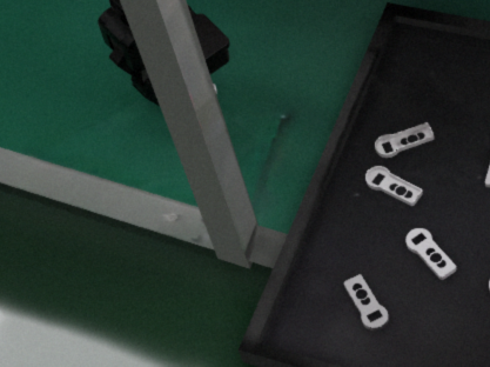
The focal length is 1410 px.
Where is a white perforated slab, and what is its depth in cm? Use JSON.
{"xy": [422, 128], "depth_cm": 139.5}
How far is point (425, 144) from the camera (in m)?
1.386
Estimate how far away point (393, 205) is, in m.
1.352
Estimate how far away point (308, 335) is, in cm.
128.9
